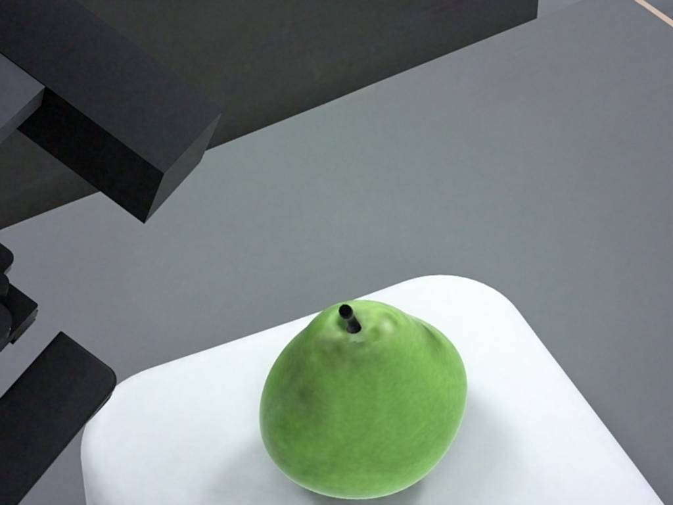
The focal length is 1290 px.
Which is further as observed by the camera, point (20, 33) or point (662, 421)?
point (662, 421)

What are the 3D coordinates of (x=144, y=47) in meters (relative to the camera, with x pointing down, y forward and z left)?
(-0.150, 0.941, 0.140)

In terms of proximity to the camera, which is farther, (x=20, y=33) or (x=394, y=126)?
(x=394, y=126)

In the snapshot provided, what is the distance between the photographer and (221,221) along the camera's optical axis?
71.8 cm

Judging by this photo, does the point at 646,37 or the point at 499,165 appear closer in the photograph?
the point at 499,165

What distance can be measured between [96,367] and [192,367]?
17.9cm

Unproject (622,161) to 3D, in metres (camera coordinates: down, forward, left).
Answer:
(-0.052, 0.741, -0.164)

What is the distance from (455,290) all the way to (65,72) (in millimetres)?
264

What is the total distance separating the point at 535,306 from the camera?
661mm

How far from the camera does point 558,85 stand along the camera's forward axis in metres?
0.795

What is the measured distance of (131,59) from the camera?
0.315 meters

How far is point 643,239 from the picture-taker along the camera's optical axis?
2.274 ft

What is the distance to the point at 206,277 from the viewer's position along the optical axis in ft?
2.251

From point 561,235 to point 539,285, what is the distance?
41mm

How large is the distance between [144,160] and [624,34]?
58.8 centimetres

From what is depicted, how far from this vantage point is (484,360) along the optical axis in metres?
0.509

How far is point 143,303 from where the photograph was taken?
674 millimetres
